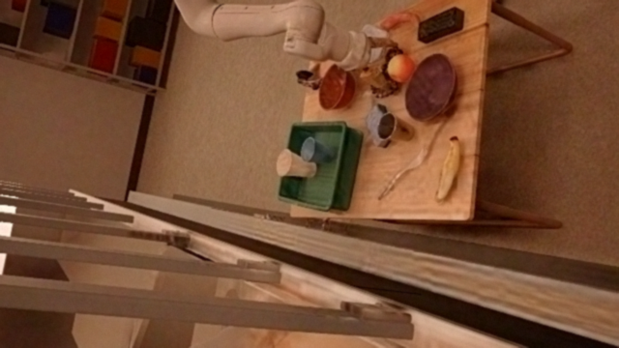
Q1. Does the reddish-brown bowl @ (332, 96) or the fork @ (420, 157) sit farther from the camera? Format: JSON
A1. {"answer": "reddish-brown bowl"}

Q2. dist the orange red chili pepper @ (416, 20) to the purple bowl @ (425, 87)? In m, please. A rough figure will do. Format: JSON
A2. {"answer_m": 0.2}

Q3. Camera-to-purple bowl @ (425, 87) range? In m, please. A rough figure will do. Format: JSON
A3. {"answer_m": 1.3}

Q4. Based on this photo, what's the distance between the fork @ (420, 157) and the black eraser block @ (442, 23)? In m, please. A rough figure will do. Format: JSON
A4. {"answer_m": 0.3}

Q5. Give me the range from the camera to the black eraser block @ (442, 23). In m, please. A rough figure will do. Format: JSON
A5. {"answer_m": 1.3}

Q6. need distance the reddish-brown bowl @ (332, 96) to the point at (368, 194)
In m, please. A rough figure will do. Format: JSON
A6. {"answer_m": 0.4}

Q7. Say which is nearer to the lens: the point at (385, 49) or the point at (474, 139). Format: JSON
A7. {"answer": "point at (474, 139)"}

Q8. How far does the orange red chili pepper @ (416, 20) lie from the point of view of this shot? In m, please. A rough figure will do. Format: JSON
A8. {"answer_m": 1.4}

